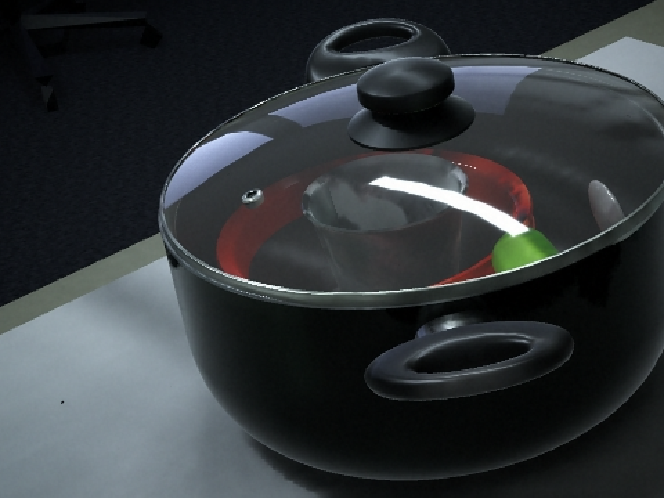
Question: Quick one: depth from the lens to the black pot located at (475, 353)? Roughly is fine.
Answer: 0.62 m or so.

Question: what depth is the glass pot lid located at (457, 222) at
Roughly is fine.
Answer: It's 0.68 m away.

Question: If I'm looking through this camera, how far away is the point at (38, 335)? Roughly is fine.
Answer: The camera is 0.90 m from the point at (38, 335).

